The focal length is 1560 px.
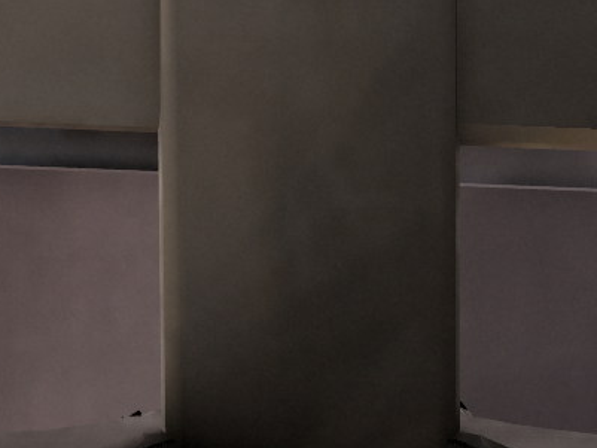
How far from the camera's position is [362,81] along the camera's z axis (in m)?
0.083

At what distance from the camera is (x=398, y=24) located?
8.3 centimetres

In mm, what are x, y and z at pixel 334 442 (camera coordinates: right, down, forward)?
(2, 12, 85)

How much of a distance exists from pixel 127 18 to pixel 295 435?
0.024m

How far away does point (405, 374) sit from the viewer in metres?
0.084

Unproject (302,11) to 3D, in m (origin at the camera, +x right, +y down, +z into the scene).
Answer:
(0.000, -0.011, 0.083)

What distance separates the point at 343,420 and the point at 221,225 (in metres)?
0.012

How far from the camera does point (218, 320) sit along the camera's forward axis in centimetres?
8.4

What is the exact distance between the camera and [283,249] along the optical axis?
8.4cm

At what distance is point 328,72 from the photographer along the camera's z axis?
0.083 metres

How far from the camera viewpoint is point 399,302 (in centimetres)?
8.4

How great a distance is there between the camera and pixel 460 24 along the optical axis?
0.084 metres

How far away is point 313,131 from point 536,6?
1.4 cm

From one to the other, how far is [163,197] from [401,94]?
14 mm

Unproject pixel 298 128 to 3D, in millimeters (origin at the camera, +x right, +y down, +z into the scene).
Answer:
(0, -5, 84)

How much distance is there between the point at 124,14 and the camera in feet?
0.276

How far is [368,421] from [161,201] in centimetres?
1.6
